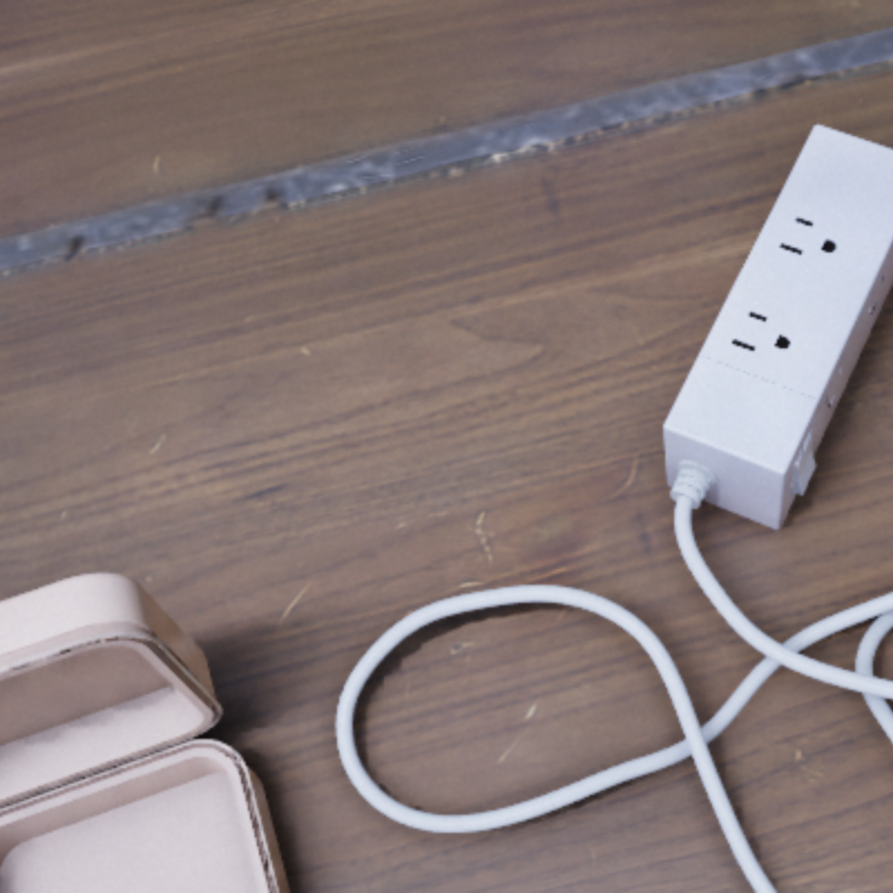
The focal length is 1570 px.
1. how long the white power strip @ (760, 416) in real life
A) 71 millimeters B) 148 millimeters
B
